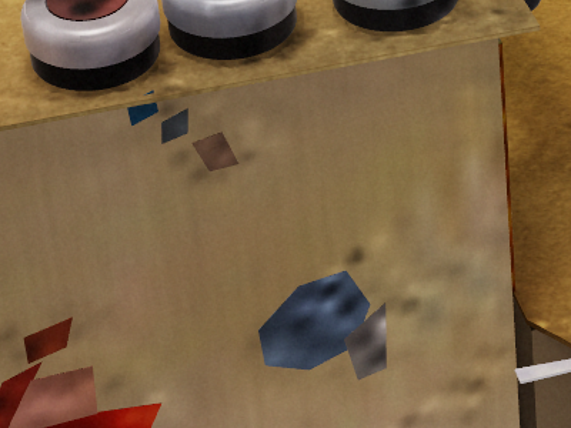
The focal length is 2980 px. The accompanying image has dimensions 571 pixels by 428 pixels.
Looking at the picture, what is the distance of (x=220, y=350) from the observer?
1676mm

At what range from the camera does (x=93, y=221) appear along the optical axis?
160.4 centimetres

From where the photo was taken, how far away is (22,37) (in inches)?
63.69

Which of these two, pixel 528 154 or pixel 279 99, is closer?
pixel 279 99

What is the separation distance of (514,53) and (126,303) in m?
0.409

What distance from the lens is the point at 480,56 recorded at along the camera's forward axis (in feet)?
5.256

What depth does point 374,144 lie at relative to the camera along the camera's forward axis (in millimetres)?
1619

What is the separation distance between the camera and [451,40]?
1.579 m

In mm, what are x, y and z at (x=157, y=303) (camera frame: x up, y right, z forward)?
(-49, -70, 1646)

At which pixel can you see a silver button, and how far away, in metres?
(224, 13), 1.562 metres

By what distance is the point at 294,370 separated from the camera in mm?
1698

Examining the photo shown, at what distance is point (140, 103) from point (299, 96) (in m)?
0.087

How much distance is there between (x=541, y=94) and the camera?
189.8 cm

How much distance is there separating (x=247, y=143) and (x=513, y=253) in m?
0.195

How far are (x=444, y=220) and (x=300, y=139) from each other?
0.354 ft

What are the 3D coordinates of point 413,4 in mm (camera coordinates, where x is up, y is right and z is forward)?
(111, 68, 1578)

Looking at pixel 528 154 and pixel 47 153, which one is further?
pixel 528 154
